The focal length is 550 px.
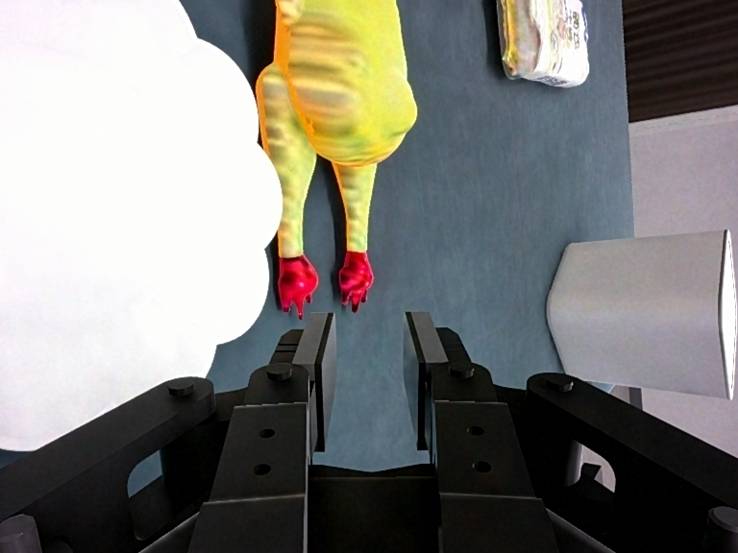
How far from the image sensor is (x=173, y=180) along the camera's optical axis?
0.233m

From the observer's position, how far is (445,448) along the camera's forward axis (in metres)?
0.079

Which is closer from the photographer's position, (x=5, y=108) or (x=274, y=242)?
(x=5, y=108)

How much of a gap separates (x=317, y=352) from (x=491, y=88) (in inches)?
16.94

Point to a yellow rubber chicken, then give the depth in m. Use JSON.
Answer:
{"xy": [318, 82], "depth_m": 0.245}

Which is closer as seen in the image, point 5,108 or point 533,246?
point 5,108

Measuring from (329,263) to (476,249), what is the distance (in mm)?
188

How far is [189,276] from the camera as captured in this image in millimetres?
235

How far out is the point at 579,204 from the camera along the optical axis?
70.0 centimetres

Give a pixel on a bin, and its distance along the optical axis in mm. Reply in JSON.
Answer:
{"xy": [668, 330], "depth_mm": 520}

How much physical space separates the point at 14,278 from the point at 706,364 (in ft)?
1.842

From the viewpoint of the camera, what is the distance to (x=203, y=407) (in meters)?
0.105

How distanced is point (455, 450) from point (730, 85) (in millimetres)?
1276

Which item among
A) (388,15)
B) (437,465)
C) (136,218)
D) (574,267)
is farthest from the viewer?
(574,267)

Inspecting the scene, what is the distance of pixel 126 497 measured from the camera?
0.299 feet

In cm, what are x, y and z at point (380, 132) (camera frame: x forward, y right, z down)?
(25.1, 0.5, -6.5)

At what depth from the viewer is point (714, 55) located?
3.460ft

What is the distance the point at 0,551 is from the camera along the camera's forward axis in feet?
0.232

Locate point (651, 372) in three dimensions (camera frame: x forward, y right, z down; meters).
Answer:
(0.568, 0.289, 0.099)
